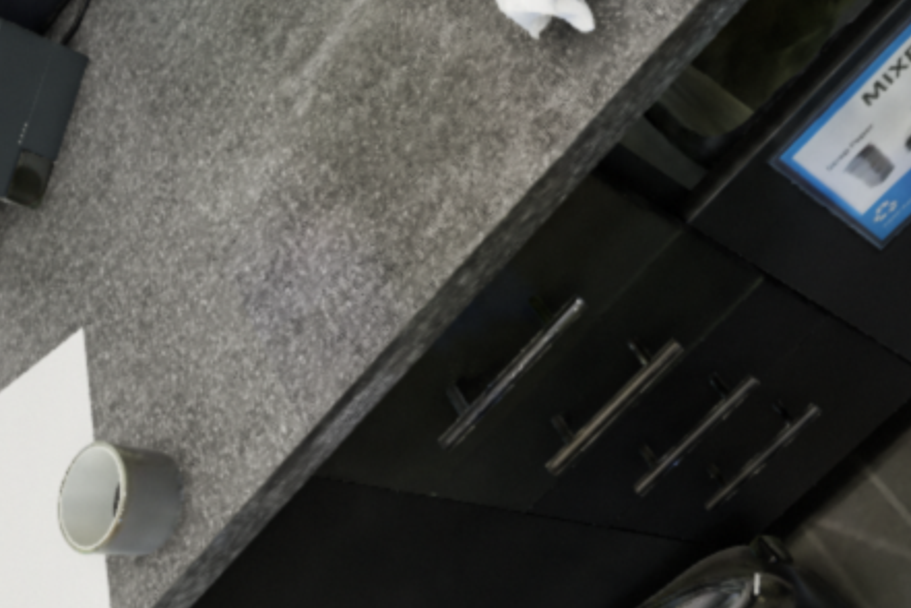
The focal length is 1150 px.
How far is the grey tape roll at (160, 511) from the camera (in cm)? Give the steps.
True span ≈ 7.8 cm
Opposite edges: (120, 444), (120, 554)
Apparent span = 554 - 444 = 110 px
Distance = focal length * true span / apparent span = 1150 * 7.8 / 110 = 81.5 cm
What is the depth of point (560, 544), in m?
1.138
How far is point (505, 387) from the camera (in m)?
0.825
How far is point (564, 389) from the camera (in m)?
0.942
